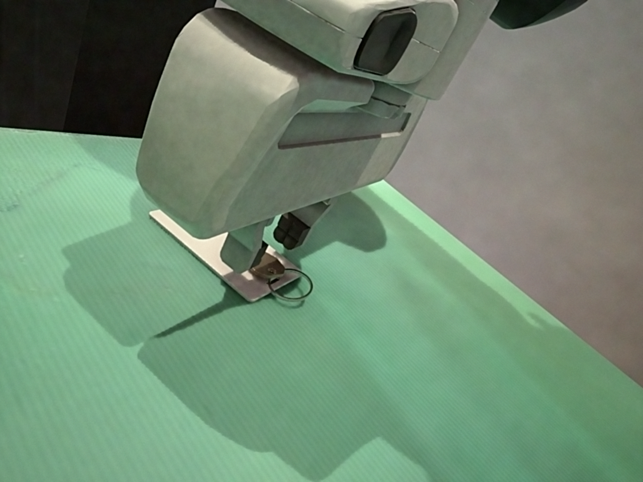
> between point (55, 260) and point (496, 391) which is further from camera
point (496, 391)
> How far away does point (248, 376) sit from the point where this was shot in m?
0.216 meters
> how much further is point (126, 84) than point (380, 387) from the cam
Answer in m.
0.212 meters
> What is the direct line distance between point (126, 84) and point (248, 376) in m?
0.361 meters
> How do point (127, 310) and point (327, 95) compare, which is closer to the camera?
point (327, 95)
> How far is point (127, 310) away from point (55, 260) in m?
0.042 meters
